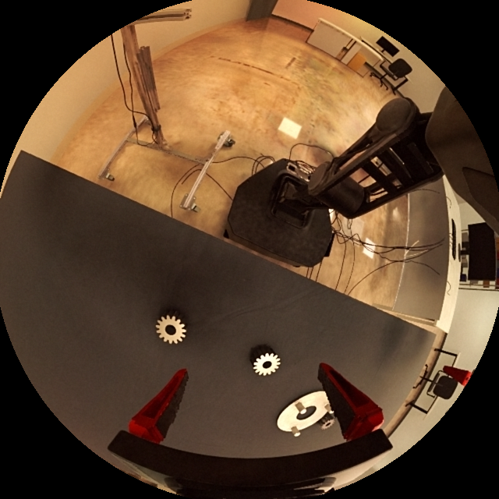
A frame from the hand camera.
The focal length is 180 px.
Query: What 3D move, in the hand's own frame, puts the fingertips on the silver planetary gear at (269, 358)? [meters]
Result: The TCP reaches the silver planetary gear at (269, 358) after a tool-frame translation of 0.026 m right, 0.075 m down and 0.116 m forward.
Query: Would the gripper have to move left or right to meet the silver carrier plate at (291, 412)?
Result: I'm going with right.
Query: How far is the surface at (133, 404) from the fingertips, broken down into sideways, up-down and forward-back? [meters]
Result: To get to the surface at (133, 404): 0.225 m left, 0.208 m down and 0.074 m forward.
